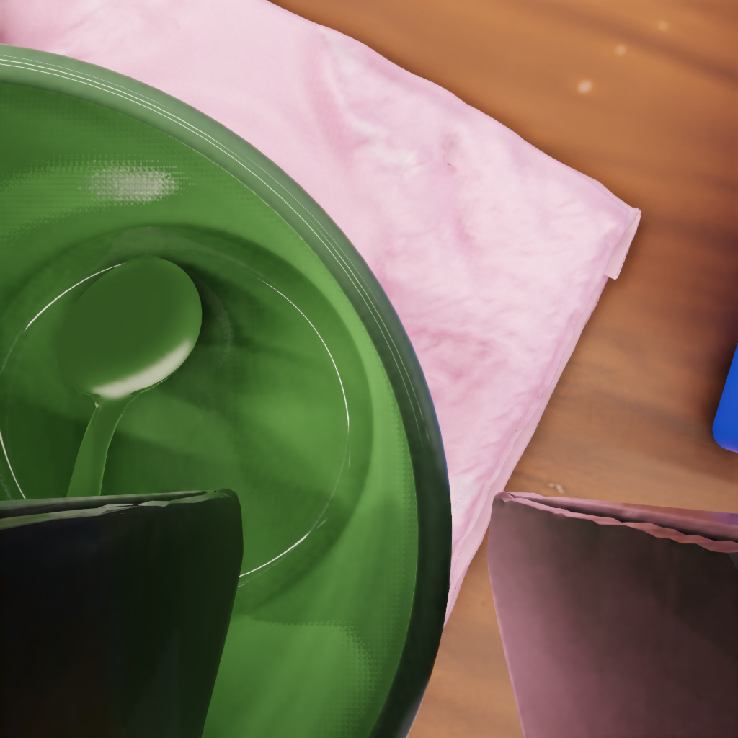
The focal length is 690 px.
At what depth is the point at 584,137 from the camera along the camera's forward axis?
0.611 feet

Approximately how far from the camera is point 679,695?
0.040 meters

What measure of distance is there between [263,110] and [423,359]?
7.4 cm

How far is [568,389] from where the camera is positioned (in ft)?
0.620

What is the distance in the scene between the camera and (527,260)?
0.174 metres

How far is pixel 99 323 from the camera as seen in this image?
15.4 centimetres

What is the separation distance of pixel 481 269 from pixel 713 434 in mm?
81

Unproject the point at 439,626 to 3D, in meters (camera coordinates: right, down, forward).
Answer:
(0.007, 0.027, 0.072)

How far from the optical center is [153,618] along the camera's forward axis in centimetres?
5.9

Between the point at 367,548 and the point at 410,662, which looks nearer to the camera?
the point at 410,662

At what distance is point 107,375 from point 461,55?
123mm

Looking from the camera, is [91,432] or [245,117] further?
[245,117]

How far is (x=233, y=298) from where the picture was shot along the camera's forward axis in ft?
0.556

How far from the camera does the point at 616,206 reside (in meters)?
0.174

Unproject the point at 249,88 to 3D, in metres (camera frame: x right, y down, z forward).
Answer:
(-0.030, -0.069, 0.170)

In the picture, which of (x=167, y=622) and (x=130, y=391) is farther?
(x=130, y=391)

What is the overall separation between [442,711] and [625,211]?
14.4 centimetres
